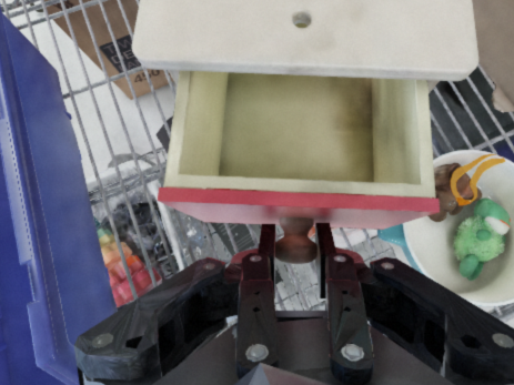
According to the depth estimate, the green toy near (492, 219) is 33.0 cm from the camera.
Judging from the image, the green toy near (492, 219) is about 6.7 cm long.
